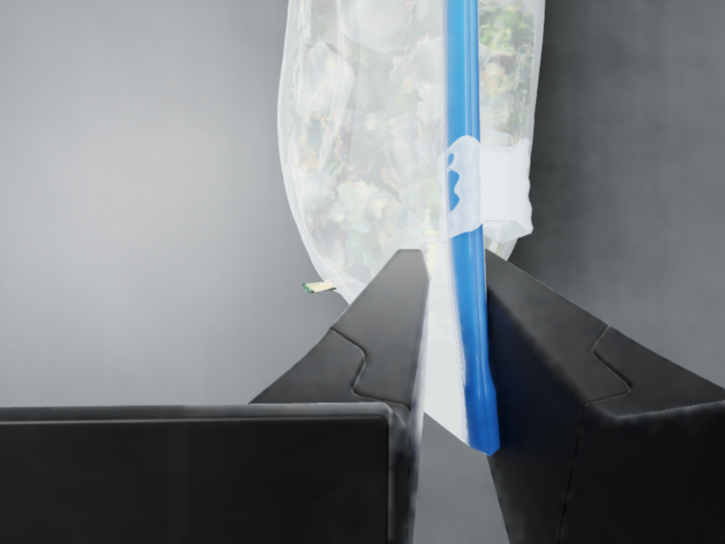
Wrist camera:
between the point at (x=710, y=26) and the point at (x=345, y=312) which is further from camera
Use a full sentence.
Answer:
Given the point at (x=710, y=26) and the point at (x=345, y=312), the farther one from the lens is the point at (x=710, y=26).
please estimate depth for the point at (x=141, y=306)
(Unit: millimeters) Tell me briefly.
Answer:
The point at (x=141, y=306) is at a depth of 256 mm.
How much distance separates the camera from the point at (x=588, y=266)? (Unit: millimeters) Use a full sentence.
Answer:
The camera sees the point at (x=588, y=266) at a depth of 250 mm.
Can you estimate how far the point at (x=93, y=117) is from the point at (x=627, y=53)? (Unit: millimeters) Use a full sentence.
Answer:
The 3D distance between the point at (x=627, y=53) and the point at (x=93, y=117) comes to 202 mm.
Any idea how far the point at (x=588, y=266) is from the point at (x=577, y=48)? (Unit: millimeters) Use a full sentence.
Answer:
The segment joining the point at (x=588, y=266) and the point at (x=577, y=48) has a length of 82 mm.
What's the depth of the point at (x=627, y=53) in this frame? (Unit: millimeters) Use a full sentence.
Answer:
In this image, the depth of the point at (x=627, y=53) is roughly 255 mm.
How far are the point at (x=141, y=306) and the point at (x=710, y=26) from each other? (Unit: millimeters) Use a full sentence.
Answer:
From the point at (x=141, y=306) to the point at (x=710, y=26) it is 236 mm.
